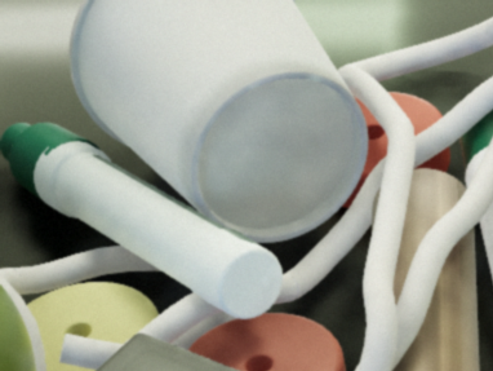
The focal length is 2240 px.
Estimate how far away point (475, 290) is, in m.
0.49
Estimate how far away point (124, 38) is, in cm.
52.0
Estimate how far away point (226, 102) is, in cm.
48.8
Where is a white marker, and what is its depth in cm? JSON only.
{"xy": [121, 201], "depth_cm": 50.8}
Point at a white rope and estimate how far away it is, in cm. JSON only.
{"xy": [383, 322], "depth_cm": 44.3}
